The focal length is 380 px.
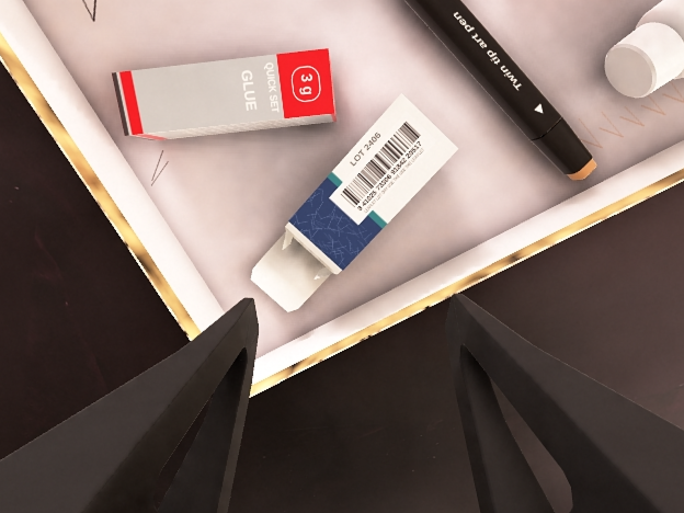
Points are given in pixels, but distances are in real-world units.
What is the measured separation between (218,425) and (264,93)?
13.2 cm

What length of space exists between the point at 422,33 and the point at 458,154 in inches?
2.35

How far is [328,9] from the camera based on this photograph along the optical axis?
179mm

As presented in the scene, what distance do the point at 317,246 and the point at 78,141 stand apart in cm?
11.9

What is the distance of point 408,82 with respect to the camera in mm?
185

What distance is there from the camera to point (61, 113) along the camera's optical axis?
0.17 meters

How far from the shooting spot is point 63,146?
0.16 metres

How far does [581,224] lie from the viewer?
16.8 cm

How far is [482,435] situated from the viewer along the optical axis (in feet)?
0.30

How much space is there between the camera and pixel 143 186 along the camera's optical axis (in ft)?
0.65

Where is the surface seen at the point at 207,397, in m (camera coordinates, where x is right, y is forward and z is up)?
(-0.028, 0.079, -0.029)

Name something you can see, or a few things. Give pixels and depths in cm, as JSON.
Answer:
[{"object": "black marker", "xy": [457, 15], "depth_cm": 16.5}]

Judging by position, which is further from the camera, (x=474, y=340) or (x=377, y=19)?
(x=377, y=19)

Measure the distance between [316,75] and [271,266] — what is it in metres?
0.10

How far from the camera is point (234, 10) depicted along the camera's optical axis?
7.09 inches

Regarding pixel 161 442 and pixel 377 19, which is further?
pixel 377 19

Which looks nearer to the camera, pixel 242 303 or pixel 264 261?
pixel 242 303

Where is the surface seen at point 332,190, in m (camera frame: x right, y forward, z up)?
(-0.004, 0.164, 0.029)
